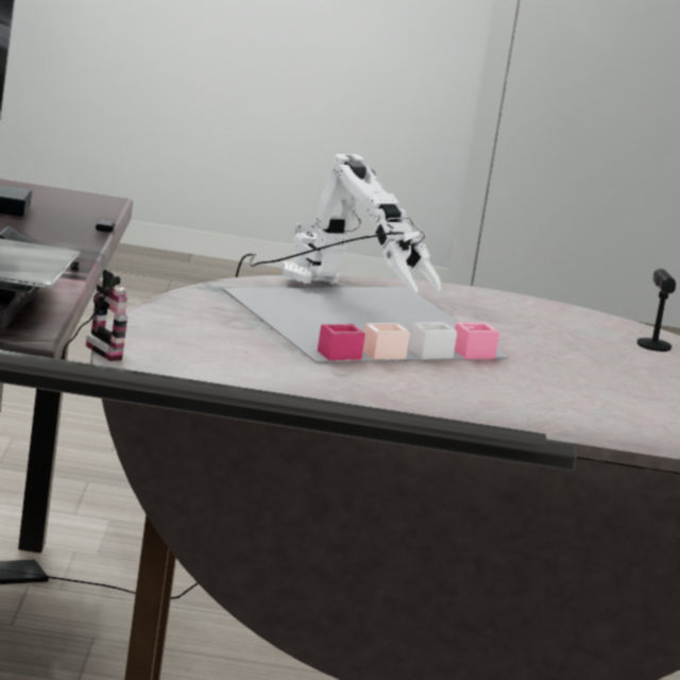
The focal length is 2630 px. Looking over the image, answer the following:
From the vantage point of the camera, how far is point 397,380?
4.414 meters

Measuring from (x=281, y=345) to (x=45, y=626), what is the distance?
35.95 inches

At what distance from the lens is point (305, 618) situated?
4359 mm

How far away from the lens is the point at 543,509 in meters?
4.278

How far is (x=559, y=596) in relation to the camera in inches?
170.18

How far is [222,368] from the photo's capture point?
4.347 metres

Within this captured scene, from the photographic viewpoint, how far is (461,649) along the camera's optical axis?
436.1cm

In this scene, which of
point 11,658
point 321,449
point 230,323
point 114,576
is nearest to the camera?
point 321,449

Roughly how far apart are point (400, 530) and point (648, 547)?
0.407 meters

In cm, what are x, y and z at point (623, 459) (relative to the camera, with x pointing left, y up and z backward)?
(-45.8, -19.3, -424.6)

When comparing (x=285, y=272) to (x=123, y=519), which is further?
(x=123, y=519)

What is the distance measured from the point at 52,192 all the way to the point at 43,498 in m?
0.636

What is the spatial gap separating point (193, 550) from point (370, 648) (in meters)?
0.337

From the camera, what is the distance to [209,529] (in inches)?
170.10

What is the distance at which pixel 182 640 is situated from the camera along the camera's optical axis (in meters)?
5.099

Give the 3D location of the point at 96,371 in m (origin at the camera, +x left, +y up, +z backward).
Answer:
(0.384, -0.049, -4.142)

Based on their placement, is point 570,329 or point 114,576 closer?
point 570,329
